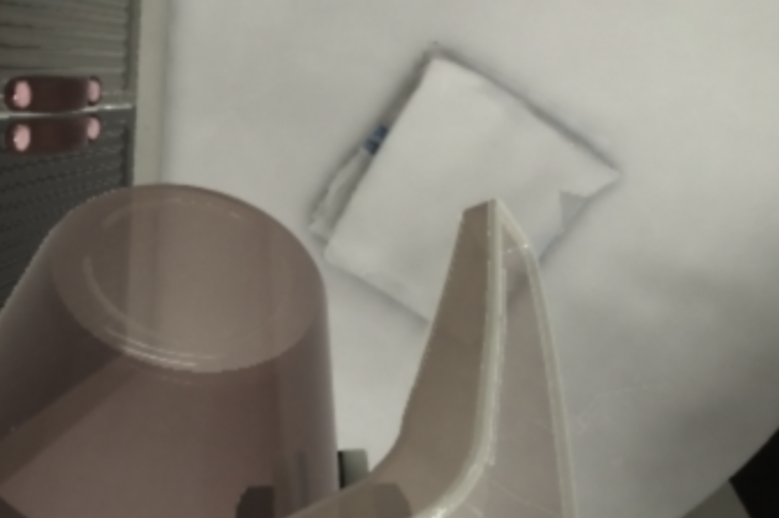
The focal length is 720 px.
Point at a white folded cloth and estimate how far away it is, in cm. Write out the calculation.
Position in the image: (479, 123)
Edge pixels: (393, 295), (534, 92)
Size in the image = √((534 − 393)² + (295 − 92)²) = 247 px
Actual size ≈ 17.6 cm
Depth = focal length × actual size / size in the image = 720 × 17.6 / 247 = 51.3 cm
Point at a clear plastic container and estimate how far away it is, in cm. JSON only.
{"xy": [165, 502], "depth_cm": 9.4}
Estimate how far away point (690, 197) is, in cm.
49.1
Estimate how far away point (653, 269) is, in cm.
50.7
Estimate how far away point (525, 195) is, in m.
0.505
